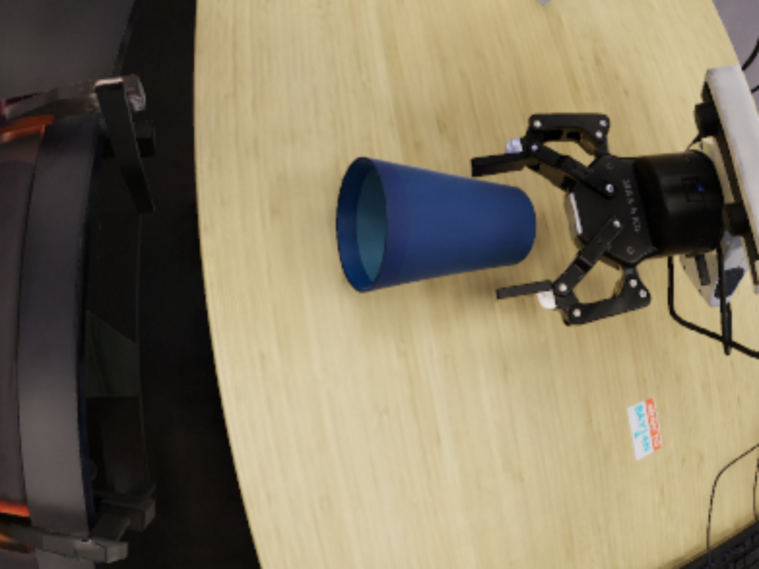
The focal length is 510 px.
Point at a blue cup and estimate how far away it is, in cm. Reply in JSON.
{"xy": [476, 226], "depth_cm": 31.6}
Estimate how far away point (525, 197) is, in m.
0.35
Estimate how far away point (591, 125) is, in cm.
33.1
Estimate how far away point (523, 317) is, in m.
0.40
